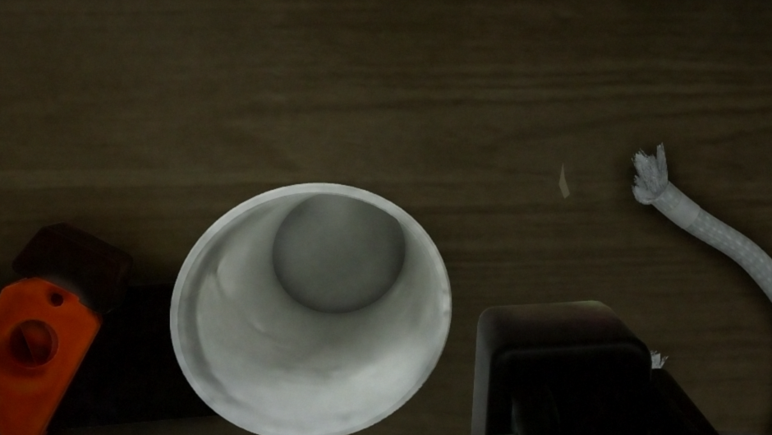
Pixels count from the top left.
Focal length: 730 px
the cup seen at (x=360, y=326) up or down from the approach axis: down
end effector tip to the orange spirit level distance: 26.8 cm
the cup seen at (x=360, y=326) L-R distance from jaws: left 6.9 cm
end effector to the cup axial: 15.3 cm
